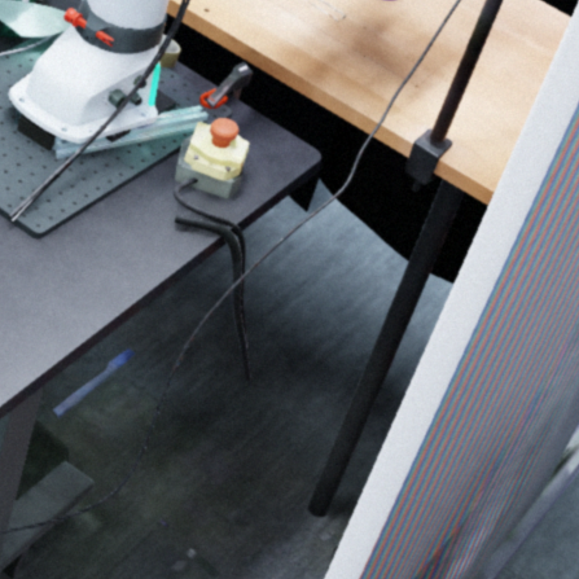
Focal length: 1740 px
> Looking at this photo, what's the depth of the stop button located at (228, 150)?
8 ft
> Looking at this photo, what's the depth of the point at (1, 305)?
7 ft
> Looking at this photo, what's the depth of the point at (526, 1)?
10 ft
> Looking at this photo, what's the depth of the point at (127, 87)?
8 ft
> Looking at this photo, what's the depth of the point at (20, 490)?
10 ft
